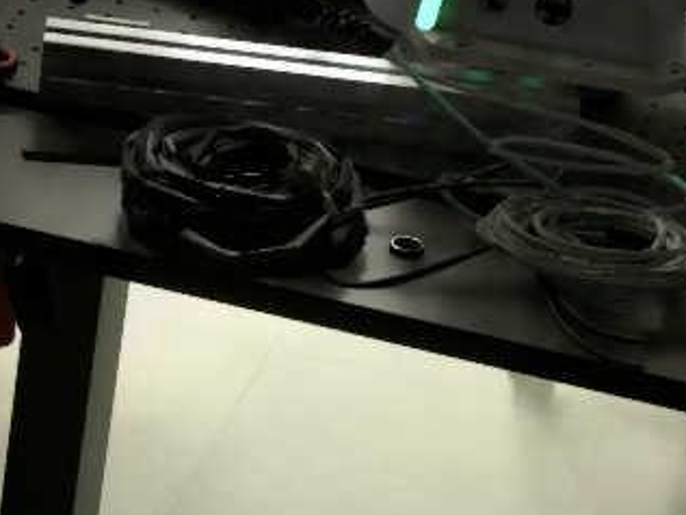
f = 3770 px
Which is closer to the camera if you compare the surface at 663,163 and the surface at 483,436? The surface at 663,163
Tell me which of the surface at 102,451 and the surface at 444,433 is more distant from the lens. The surface at 444,433
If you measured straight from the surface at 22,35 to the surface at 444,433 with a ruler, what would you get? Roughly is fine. Roughly 1.3 m
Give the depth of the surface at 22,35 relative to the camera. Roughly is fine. Roughly 2.4 m
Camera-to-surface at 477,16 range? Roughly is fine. Roughly 2.3 m
